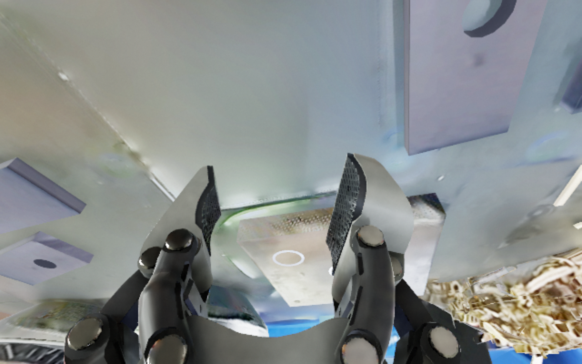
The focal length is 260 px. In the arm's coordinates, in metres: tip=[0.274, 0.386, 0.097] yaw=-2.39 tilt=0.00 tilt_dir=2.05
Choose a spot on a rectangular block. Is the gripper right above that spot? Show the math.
Rectangular block: at (20, 256)
Spot straight below the gripper: (280, 134)
Gap right in the image ≈ -0.236 m
Gap up in the image ≈ -0.138 m
Image right, in the arm's axes = (cos(yaw), sin(yaw)) = (cos(-2.39), sin(-2.39)) = (-0.731, -0.683)
Image up, in the arm's axes = (-sin(yaw), cos(yaw)) = (0.683, -0.731)
Move = gap right · image right + gap up · image up = -0.236 · (-0.731, -0.683) + (-0.138) · (0.683, -0.731) = (0.078, 0.262) m
Target = tip + move = (0.274, 0.386) + (0.078, 0.262) = (0.352, 0.648) m
Length of the move = √(0.078² + 0.262²) = 0.273 m
Lined up (within 0.02 m)? 0.273 ≥ 0.02, so no
